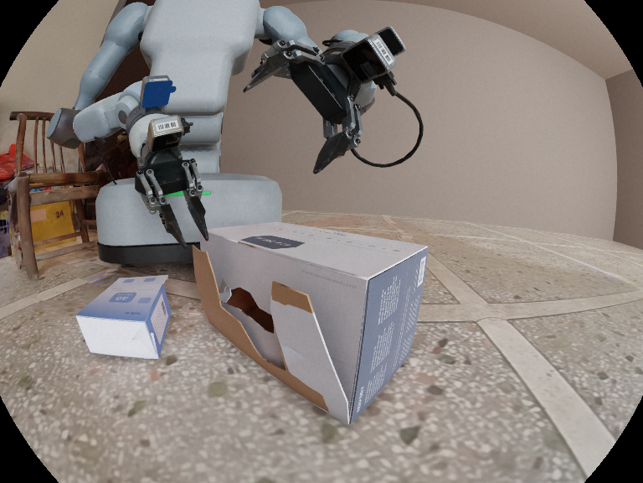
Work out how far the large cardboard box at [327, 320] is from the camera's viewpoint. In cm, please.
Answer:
19.1
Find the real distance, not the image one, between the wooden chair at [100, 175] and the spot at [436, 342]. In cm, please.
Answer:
109.4
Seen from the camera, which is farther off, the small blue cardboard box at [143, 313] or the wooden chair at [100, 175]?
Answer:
wooden chair
